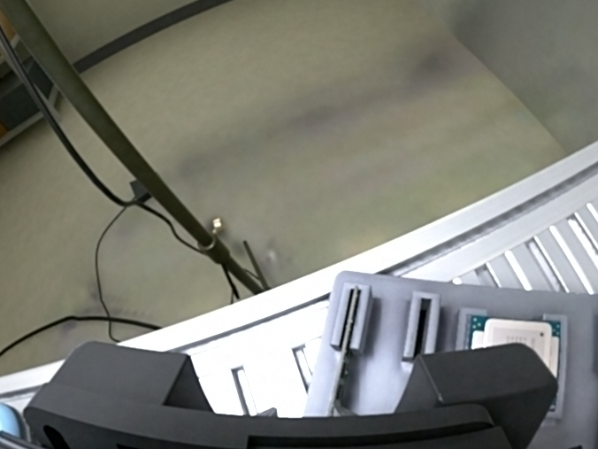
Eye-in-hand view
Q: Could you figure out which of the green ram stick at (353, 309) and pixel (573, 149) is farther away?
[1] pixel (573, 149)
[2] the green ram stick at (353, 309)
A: 1
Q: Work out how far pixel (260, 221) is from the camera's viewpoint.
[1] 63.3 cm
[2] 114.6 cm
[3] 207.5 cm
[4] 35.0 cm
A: 2
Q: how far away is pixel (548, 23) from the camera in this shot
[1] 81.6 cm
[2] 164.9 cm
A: 1
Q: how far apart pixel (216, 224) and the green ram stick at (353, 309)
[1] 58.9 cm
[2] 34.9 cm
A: 2
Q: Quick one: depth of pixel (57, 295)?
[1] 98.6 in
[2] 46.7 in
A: 2
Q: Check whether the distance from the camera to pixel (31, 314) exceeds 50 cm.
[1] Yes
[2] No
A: 1
